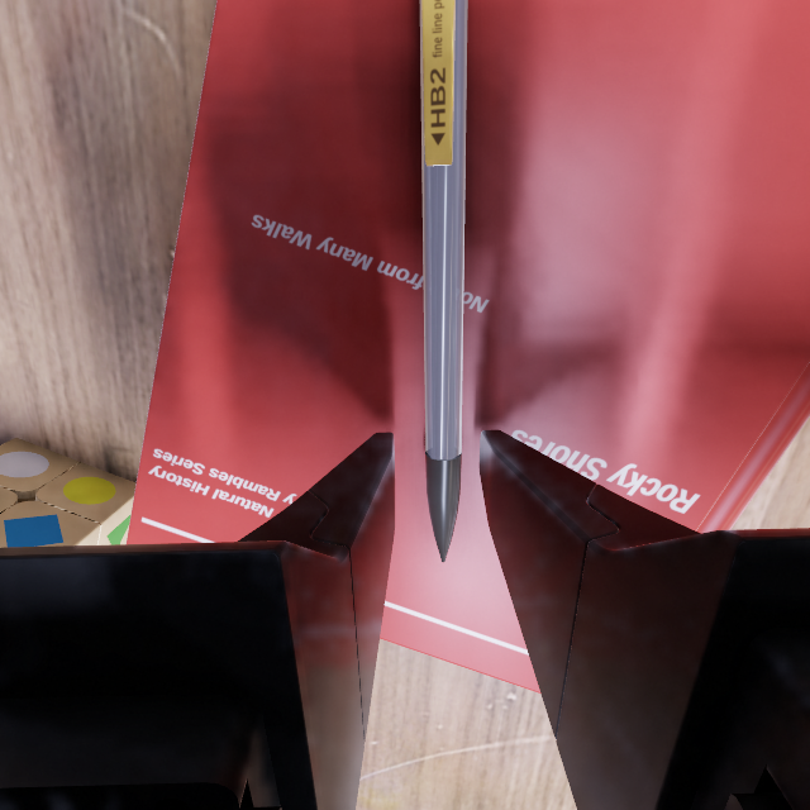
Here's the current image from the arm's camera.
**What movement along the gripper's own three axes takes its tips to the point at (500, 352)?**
1.5cm to the right, 2.1cm up and 1.0cm forward

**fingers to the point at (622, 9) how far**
9.2cm

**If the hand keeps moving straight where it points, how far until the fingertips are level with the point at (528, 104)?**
1.3cm

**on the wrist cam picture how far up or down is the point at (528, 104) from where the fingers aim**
7.0cm up

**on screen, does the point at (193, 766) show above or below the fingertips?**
below

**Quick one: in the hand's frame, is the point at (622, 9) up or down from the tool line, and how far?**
8.5cm up

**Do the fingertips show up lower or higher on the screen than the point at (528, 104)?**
lower

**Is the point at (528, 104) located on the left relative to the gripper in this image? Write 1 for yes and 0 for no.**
0

